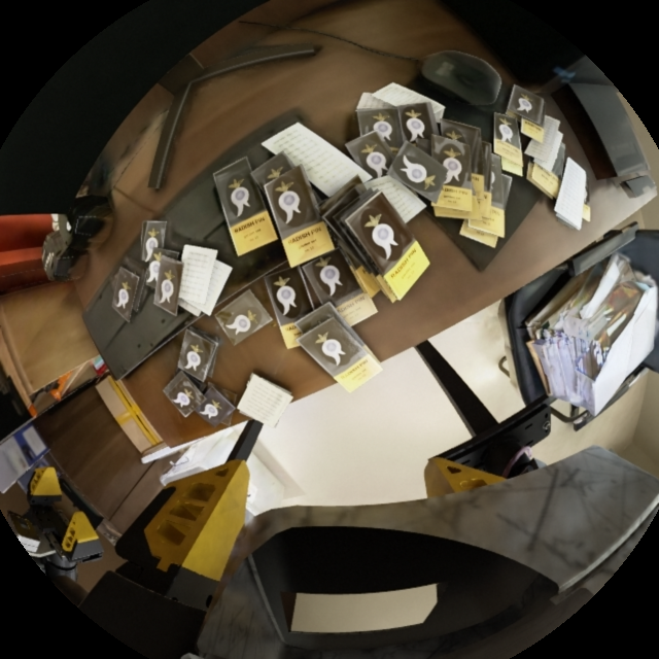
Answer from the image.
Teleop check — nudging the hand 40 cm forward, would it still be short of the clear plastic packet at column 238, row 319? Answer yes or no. no
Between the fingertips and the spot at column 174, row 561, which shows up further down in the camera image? the spot at column 174, row 561
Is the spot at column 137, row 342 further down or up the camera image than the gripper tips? up
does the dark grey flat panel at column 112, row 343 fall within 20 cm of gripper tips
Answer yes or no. no
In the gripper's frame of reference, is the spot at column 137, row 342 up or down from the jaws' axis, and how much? 4.3 cm down
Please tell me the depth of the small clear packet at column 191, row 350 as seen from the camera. about 28.3 cm
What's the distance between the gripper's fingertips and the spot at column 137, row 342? about 31.7 cm
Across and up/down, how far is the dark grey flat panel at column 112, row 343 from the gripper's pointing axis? 32.0 cm to the left, 4.8 cm down
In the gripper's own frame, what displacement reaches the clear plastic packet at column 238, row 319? 10.5 cm to the left, 1.7 cm down, 18.5 cm forward
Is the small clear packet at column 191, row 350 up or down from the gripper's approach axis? down
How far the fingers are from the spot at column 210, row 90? about 40.6 cm
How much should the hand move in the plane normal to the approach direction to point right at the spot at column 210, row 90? 15.3 cm to the left, 27.3 cm up
